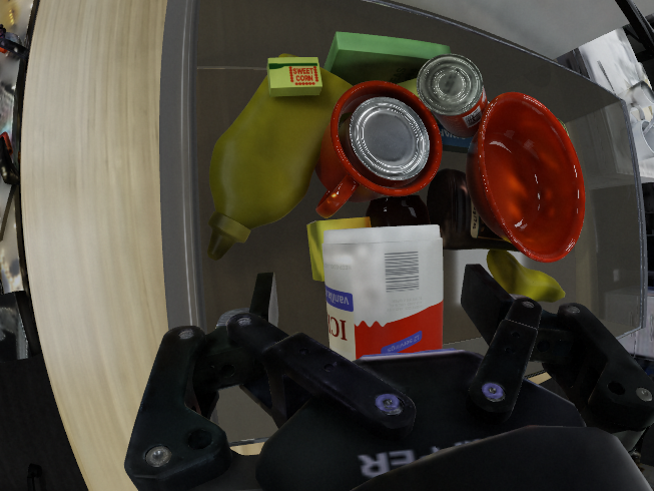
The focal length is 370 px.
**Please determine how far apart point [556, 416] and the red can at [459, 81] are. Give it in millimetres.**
258

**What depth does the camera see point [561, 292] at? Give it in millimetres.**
379

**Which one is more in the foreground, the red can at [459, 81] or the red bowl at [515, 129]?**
red can

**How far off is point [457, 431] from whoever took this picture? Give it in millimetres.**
70

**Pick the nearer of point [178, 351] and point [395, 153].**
point [178, 351]

